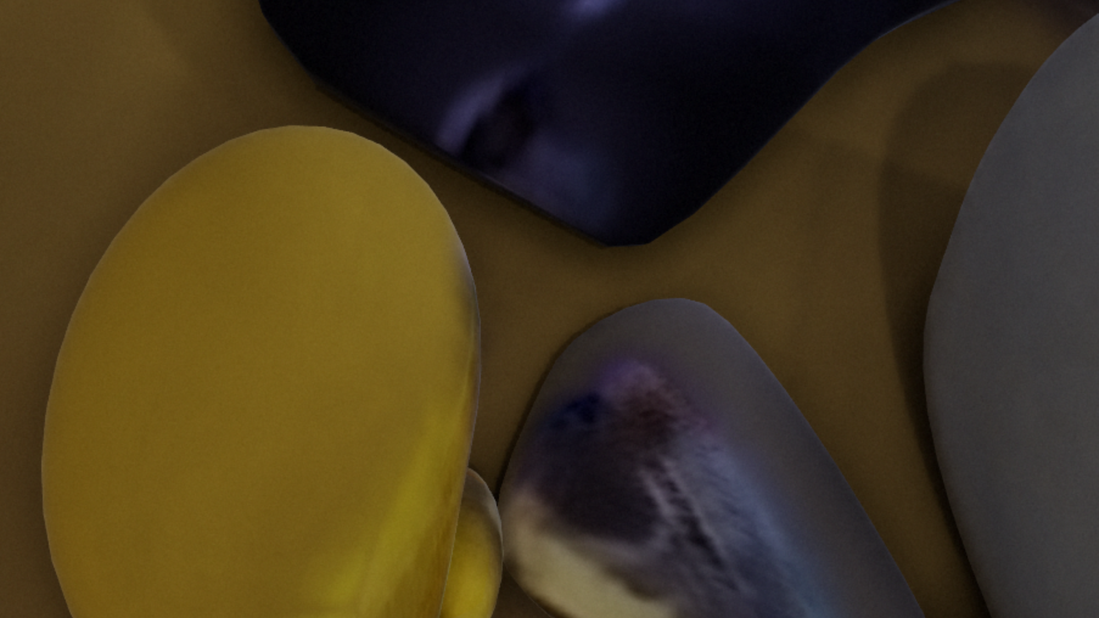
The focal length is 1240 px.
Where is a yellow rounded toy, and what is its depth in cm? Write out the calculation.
Pixel: (295, 366)
Edge pixels: (41, 473), (474, 428)
Apparent size = √((474 - 41)² + (473 - 428)²) = 435 px
Real size ≈ 8.3 cm
Distance = focal length · real size / apparent size = 1240 · 8.3 / 435 = 23.7 cm
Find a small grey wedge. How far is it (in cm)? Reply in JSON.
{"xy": [700, 578], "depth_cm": 25.2}
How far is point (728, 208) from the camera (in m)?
0.34
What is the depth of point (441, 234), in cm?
25.9
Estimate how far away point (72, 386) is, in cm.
23.6
